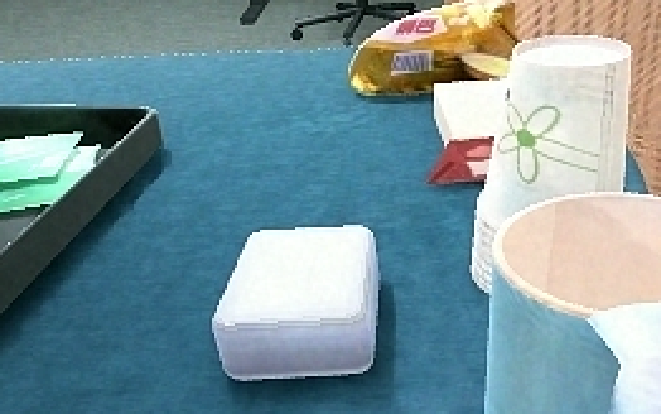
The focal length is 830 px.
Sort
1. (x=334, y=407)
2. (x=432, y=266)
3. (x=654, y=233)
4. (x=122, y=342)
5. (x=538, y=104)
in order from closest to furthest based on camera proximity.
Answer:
(x=654, y=233) → (x=334, y=407) → (x=538, y=104) → (x=122, y=342) → (x=432, y=266)

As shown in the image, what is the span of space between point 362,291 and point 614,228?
0.399ft

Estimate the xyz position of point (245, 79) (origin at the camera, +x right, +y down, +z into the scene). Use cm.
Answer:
(-7.8, -11.7, 77.6)

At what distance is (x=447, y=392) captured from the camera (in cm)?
34.2

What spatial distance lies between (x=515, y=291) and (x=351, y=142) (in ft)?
1.273

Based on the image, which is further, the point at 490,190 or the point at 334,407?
the point at 490,190

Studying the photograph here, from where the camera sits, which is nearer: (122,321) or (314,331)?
(314,331)

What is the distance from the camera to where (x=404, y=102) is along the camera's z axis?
0.684 meters

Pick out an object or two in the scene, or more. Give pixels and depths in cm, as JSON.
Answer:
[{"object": "white rounded block", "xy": [278, 273], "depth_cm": 38.2}]

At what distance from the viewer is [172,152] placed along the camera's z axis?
0.619 metres

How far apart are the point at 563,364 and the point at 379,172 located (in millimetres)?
340

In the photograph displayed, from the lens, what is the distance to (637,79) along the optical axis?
86.0cm

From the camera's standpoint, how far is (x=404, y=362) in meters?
0.363

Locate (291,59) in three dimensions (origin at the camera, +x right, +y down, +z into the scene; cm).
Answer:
(-3.8, -14.5, 82.7)

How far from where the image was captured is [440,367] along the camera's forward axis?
35.8 centimetres

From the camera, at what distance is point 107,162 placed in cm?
52.8

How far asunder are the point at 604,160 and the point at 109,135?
388 mm

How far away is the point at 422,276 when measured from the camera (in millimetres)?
429
